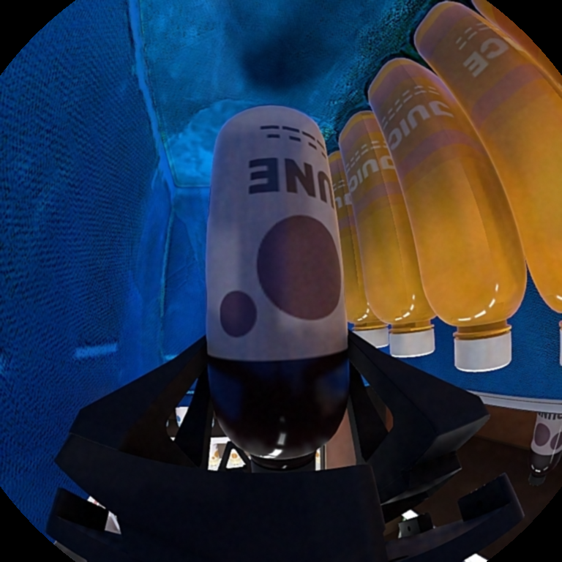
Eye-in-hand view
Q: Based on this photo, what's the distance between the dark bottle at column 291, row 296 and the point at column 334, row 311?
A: About 0.019 m
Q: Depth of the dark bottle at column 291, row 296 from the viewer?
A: About 0.081 m
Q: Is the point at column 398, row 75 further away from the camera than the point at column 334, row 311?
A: Yes
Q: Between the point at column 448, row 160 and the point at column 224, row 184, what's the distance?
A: About 0.122 m
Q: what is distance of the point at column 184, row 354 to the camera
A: About 0.081 m
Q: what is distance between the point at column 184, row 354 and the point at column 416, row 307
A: About 0.153 m
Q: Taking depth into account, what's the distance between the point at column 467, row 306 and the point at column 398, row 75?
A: About 0.170 m
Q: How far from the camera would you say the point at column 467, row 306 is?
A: About 0.100 m
